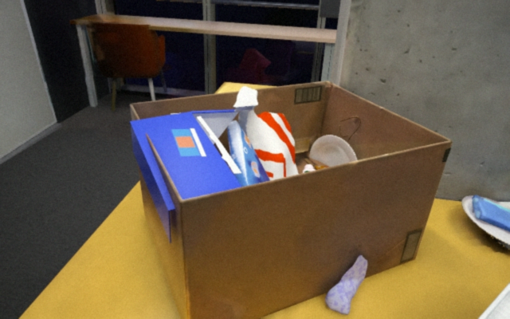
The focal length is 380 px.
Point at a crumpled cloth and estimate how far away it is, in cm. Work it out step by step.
Position in the image: (342, 294)
Opposite edges: (334, 310), (358, 256)
Size in pixels = sqrt((358 - 334)^2 + (310 - 256)^2) = 59 px
Physical size: about 10.1 cm
Depth = focal length * physical size / size in pixels = 380 * 10.1 / 59 = 65.1 cm
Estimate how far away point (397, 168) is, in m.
0.60
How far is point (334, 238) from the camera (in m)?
0.61
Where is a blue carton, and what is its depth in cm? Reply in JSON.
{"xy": [194, 148], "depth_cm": 59.5}
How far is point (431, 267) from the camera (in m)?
0.74
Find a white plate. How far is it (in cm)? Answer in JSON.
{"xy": [504, 234], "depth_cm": 81.5}
